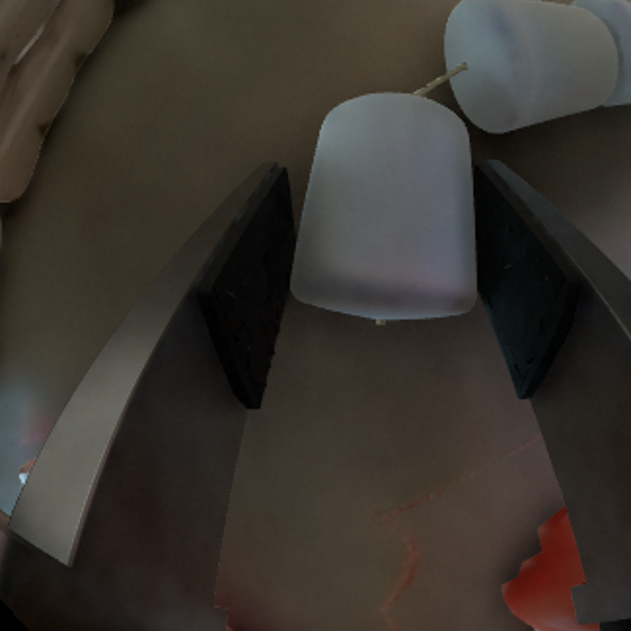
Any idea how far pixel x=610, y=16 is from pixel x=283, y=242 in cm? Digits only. 10.7
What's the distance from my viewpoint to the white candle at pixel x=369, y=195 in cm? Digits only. 5.4
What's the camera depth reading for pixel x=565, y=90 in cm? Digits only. 5.4
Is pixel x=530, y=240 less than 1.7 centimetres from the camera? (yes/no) no
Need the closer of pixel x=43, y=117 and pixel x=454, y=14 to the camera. pixel x=454, y=14
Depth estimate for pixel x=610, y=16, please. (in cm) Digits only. 4.3
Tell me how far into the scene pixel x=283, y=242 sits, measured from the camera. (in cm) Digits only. 6.9
